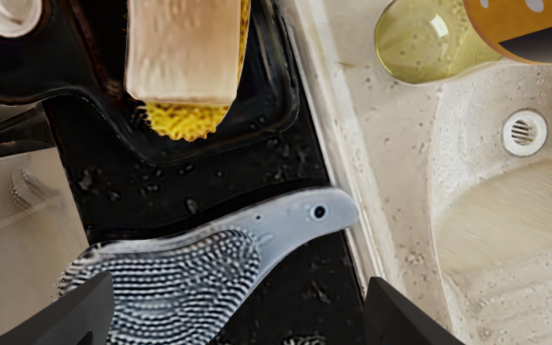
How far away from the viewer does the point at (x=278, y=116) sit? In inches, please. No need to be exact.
~9 in.
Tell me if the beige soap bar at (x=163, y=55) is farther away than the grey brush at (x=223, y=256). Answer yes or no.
No.
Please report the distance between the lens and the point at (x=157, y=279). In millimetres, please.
~220 mm.
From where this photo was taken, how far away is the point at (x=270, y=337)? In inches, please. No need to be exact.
~10 in.
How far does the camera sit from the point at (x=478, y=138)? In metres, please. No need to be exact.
~0.50 m.
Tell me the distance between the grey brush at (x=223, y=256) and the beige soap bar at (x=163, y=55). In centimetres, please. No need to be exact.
~11 cm.
